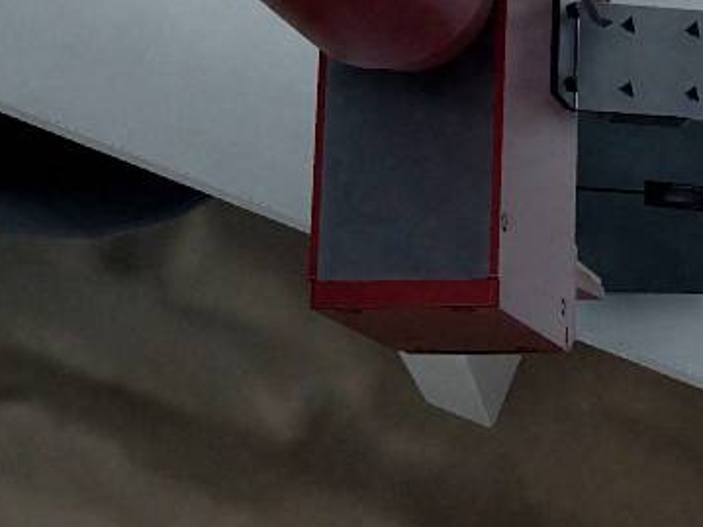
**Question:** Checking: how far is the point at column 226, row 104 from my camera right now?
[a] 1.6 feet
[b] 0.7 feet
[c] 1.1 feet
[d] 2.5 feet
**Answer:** [d]

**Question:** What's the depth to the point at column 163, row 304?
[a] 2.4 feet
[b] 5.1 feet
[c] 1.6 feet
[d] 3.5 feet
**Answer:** [b]

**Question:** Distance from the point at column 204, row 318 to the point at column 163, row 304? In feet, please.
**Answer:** 0.1 feet

